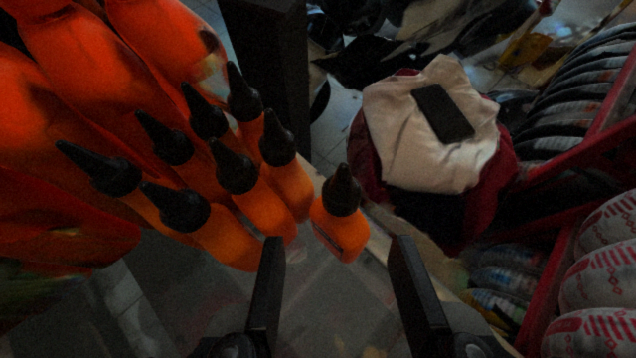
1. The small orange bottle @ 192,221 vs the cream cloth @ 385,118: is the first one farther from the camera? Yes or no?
No.
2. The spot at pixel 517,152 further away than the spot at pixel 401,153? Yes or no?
Yes.
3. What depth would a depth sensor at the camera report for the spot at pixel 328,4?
40 in.
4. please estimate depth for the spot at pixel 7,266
7 in.
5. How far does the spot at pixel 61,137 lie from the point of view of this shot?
6 in.
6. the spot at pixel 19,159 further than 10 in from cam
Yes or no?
No.
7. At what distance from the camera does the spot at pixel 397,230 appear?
23 in.
